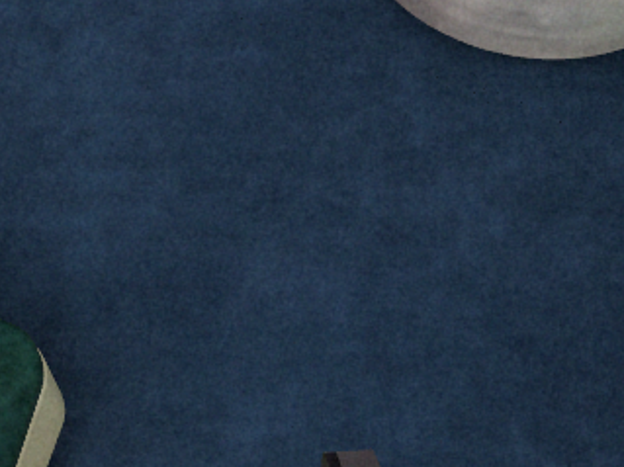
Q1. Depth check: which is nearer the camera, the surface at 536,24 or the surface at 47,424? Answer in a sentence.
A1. Of the surface at 536,24 and the surface at 47,424, nearest the camera position is the surface at 47,424.

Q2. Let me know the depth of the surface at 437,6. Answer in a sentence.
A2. From the viewpoint of this photo, the surface at 437,6 is 33.1 cm away.

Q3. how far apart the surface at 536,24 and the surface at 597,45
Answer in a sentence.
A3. The surface at 597,45 lies at a distance from the surface at 536,24 of about 2.1 cm.

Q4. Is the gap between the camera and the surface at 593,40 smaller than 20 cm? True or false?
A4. False

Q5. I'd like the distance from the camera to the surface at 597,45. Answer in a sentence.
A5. The camera is separated from the surface at 597,45 by 32.9 cm.

